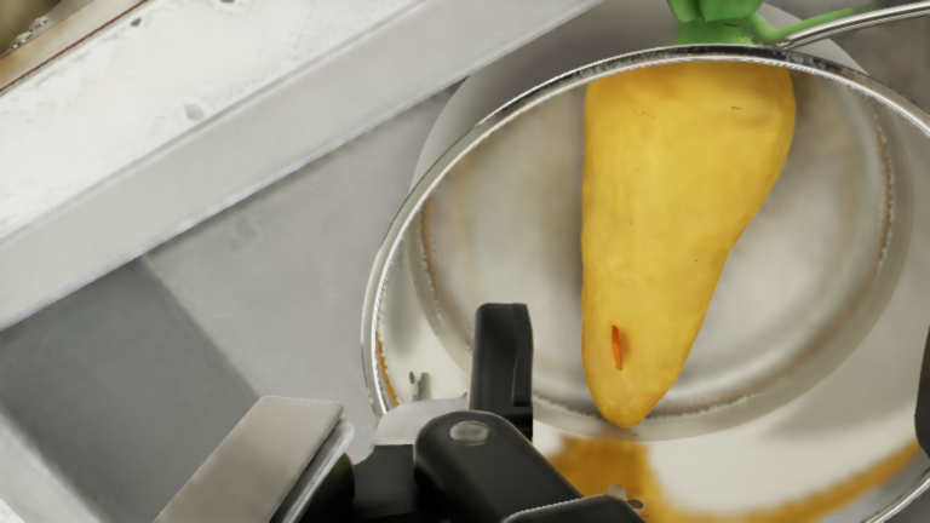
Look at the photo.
Question: you're the gripper. is the yellow toy carrot seen at (659, 241) less than 0.1 m from your fingertips?
Answer: yes

Question: To line the hand up with the spot at (539, 415), how far left or right, and how far up or down? Report lengths in metres. Just the number. Use signs: + is left and up.
Answer: [0.022, -0.069]

Question: you're the gripper. is the spot at (787, 319) less than 0.2 m from your fingertips?
Answer: yes

Question: If you want to line up with the spot at (342, 329), is it a left or a right move?
Answer: left

Question: From where this photo was taken, how far away is the spot at (539, 415)? Report lengths in metres. Just the number.
Answer: 0.289

